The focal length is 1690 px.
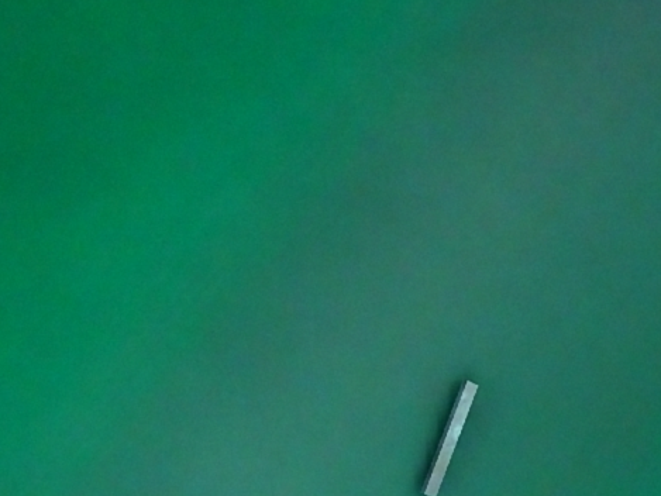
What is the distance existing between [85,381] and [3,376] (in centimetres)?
1.7

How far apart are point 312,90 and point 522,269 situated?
64 mm

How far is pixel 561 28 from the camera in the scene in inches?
14.73

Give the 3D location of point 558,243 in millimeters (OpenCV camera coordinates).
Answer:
(50, -1, 378)

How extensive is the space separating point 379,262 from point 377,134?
0.03 m

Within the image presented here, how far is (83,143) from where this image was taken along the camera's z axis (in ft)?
1.07

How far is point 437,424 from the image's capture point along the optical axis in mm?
367

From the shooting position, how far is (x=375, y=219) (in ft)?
1.17

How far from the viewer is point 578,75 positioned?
1.237ft

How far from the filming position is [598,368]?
384mm

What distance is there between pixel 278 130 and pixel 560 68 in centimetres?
6.8

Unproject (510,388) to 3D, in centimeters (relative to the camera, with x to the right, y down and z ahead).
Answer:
(3.9, 3.1, 37.4)

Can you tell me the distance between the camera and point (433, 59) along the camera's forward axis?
361 millimetres

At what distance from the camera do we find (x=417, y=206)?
361 millimetres

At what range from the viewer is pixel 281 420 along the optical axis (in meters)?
0.35

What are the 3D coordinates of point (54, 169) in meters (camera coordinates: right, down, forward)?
(-0.053, -0.015, 0.324)

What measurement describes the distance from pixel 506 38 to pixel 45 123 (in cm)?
10.5
